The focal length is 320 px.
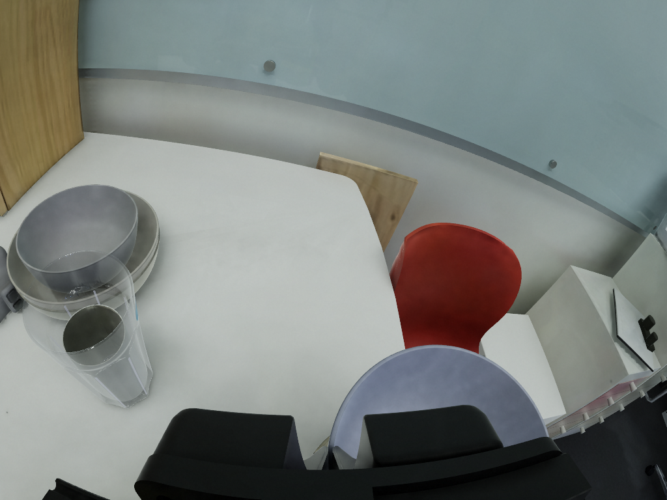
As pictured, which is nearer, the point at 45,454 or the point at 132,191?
the point at 45,454

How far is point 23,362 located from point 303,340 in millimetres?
352

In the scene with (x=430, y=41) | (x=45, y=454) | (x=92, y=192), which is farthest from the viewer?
(x=430, y=41)

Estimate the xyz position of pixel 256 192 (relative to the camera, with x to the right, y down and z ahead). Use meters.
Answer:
(-0.141, -0.106, 0.572)

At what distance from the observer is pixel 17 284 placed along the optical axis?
244 mm

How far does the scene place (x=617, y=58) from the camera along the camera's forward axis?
1.593 feet

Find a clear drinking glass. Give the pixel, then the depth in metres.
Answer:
(118, 355), 0.188 metres

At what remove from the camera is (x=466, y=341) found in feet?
2.26

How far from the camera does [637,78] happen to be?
0.51 m

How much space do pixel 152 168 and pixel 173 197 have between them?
111 mm

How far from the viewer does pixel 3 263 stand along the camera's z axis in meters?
0.26

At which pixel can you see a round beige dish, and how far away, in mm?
(143, 275), 326 mm

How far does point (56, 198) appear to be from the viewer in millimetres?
322

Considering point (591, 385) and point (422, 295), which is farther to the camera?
point (591, 385)

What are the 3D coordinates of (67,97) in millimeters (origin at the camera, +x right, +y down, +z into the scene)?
(-552, -317, 449)

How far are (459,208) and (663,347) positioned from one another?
0.92 m

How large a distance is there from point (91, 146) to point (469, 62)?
846mm

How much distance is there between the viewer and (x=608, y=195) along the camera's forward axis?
783 mm

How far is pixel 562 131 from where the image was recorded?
25.59 inches
